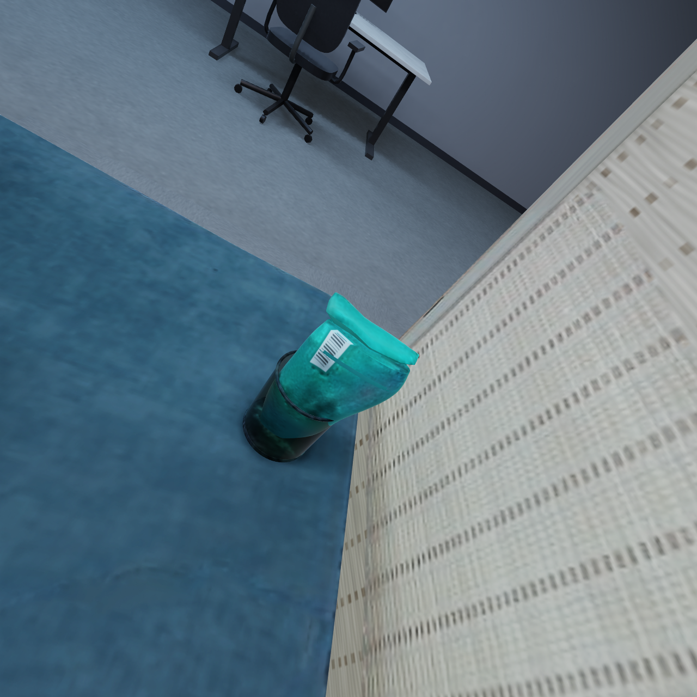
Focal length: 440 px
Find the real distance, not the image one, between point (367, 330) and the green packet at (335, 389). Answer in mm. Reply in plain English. They're about 62 mm apart.
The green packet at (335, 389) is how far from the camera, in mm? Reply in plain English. Approximately 405 mm.
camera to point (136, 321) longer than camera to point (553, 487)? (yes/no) yes
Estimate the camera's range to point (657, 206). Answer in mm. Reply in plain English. I'd estimate 399 mm.
